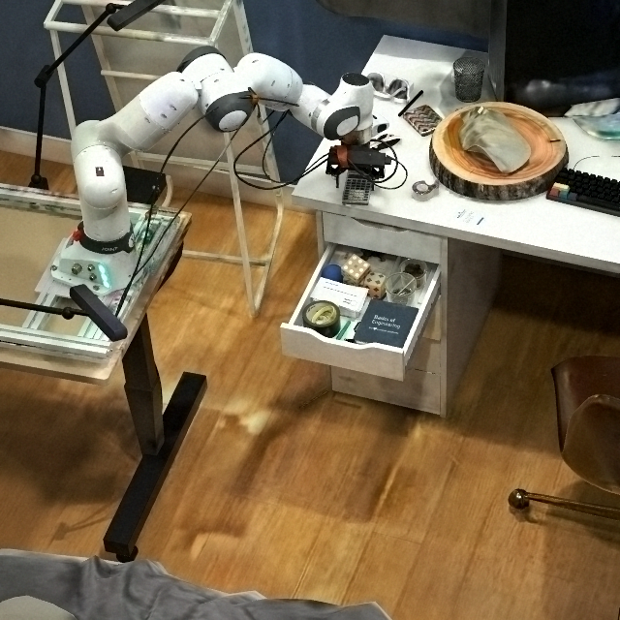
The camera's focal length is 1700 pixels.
the puzzle cube at (355, 263) range from camera = 14.6 feet
Euclidean distance the grey-green cloth at (503, 141) to point (389, 547) = 3.6 feet
real distance the open drawer at (300, 348) to point (119, 267) = 1.7 feet
depth at the grey-green cloth at (503, 141) = 14.2 feet
lens-to-point (449, 594) distance = 14.4 feet
point (61, 254) z distance from camera = 13.5 feet
farther target (point (214, 579), point (153, 137)) = point (214, 579)
